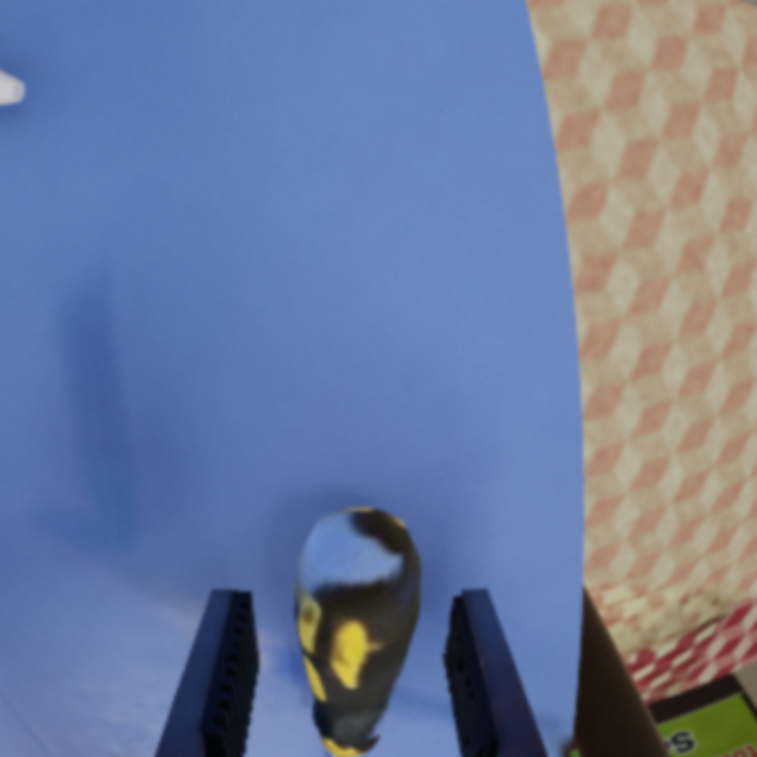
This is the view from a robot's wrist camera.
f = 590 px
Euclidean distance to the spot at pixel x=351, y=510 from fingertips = 3.1 cm
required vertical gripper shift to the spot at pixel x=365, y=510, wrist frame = 3.1 cm up
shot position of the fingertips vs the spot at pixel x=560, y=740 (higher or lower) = higher
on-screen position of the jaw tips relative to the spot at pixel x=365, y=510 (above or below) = below
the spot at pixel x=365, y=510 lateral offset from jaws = 0.3 cm right
